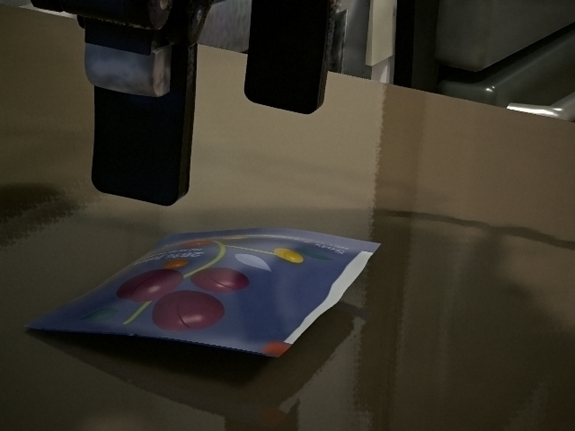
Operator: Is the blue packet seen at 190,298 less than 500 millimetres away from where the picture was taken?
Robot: Yep
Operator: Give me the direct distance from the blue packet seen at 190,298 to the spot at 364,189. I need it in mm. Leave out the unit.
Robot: 131
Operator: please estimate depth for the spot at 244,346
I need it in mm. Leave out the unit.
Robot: 338
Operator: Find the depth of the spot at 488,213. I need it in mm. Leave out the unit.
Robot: 460
